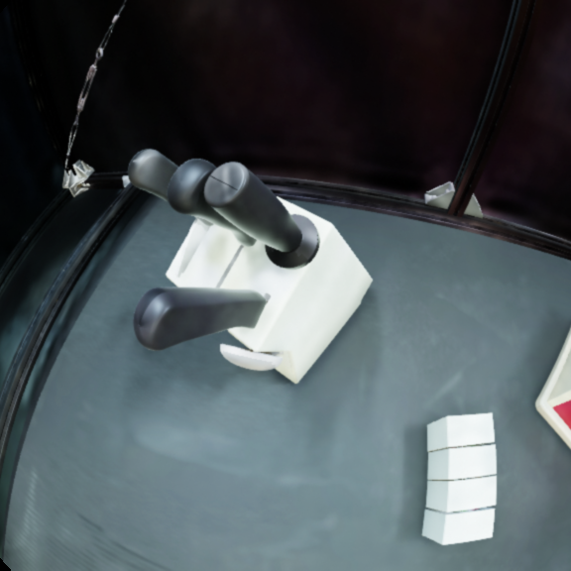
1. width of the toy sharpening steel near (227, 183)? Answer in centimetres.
About 1.5 centimetres
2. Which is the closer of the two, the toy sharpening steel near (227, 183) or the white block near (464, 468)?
The toy sharpening steel
